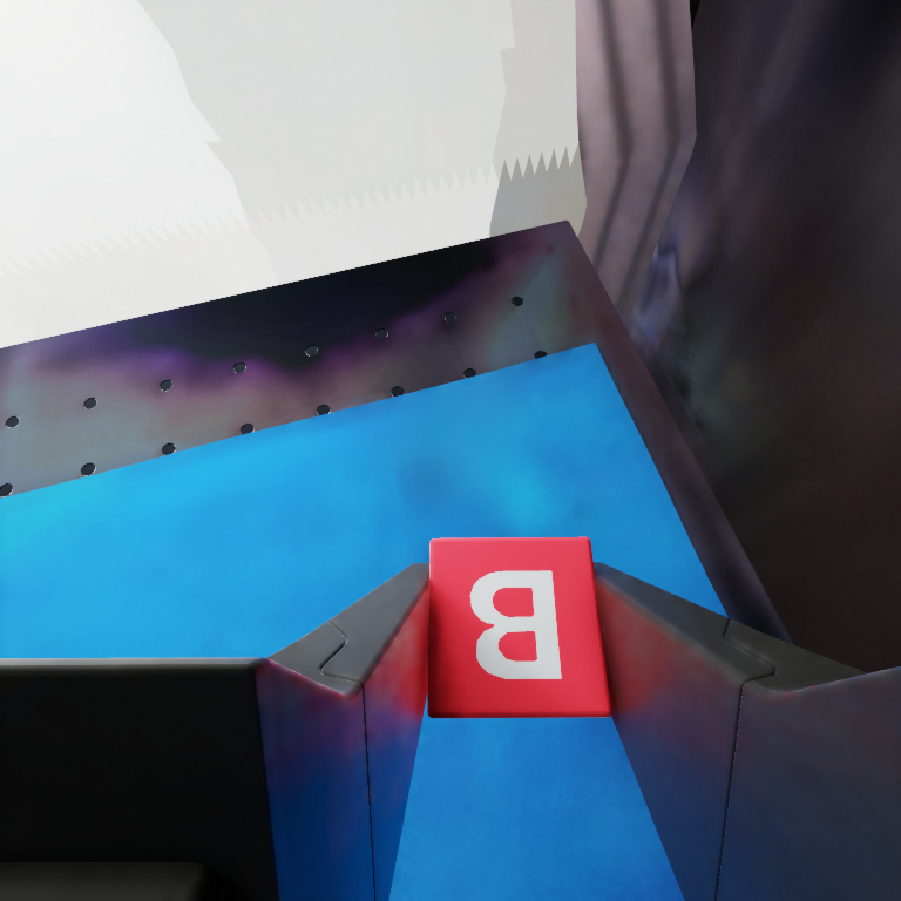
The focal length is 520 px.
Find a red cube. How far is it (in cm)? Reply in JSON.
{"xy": [486, 664], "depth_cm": 8.6}
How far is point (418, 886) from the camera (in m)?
0.14
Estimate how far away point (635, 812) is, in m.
0.14
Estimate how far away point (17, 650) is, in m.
0.17
